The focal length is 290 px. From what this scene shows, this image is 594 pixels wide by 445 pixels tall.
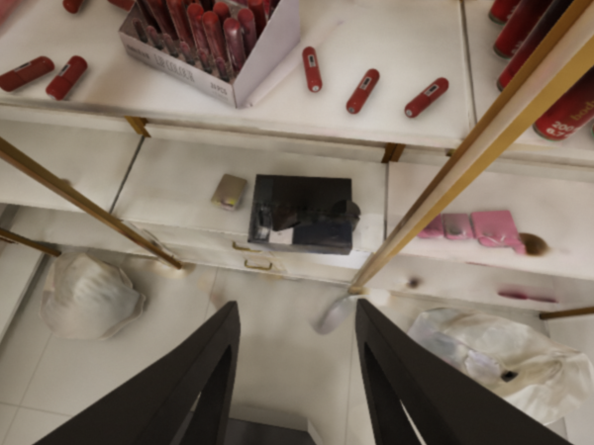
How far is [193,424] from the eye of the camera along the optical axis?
81mm

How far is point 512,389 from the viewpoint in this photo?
0.86 meters

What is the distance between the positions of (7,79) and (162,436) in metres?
0.60

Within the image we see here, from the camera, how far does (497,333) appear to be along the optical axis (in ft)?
3.18

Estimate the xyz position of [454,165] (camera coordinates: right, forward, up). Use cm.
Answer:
(21.5, 39.7, 7.8)

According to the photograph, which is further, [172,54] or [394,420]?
[172,54]

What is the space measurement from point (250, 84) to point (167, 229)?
67.5cm

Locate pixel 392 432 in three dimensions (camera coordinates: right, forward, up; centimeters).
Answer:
(2.6, 7.9, -5.8)

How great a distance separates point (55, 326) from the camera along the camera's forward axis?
116.9 cm

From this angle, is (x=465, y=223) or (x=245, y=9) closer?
(x=245, y=9)

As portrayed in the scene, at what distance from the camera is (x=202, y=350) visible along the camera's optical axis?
0.07 m

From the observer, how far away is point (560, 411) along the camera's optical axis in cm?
79.0

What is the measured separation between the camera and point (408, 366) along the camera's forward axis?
61 millimetres

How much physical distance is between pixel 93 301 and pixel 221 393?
52.11 inches

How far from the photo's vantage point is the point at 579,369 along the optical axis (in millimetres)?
820

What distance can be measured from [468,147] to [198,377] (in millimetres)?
401
